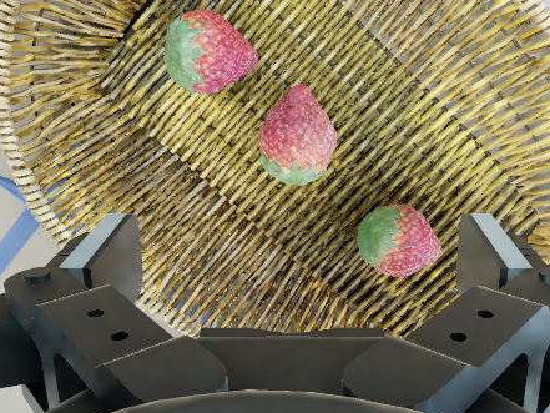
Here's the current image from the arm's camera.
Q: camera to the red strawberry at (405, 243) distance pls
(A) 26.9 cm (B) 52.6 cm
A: (A) 26.9 cm
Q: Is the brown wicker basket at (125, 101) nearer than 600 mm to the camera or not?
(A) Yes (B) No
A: (A) Yes
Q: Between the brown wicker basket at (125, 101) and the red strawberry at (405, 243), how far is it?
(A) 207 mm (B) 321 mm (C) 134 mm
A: (C) 134 mm
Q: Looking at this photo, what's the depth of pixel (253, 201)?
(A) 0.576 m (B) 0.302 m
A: (B) 0.302 m
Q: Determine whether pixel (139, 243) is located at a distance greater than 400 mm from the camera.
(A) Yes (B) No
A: (B) No
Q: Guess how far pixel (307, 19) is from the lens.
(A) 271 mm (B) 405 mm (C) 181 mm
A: (A) 271 mm
